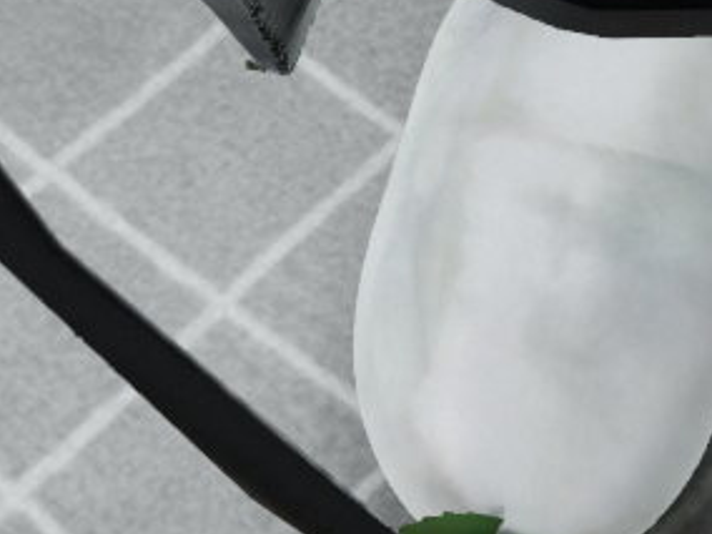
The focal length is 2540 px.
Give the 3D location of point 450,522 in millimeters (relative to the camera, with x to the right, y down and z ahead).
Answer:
(13, 35, 354)

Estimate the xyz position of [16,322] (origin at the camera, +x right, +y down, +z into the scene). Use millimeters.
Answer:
(-54, 9, 404)

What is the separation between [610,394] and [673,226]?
1.10 inches

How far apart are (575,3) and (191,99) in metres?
0.169

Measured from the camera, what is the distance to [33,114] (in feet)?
1.405

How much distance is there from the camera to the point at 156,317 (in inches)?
16.05

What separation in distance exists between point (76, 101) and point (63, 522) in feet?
0.267

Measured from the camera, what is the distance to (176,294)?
0.410m

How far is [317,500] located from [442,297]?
23.1 cm

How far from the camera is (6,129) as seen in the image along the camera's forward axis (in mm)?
426

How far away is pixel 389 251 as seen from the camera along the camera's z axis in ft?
1.226

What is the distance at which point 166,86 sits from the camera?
435 millimetres

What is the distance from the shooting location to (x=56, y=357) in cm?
40.2

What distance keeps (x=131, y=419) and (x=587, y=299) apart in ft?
0.259

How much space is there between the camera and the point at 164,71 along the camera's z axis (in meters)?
0.437

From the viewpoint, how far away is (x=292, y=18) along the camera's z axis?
0.359 meters

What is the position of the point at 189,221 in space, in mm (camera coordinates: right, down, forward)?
(-27, -7, 419)
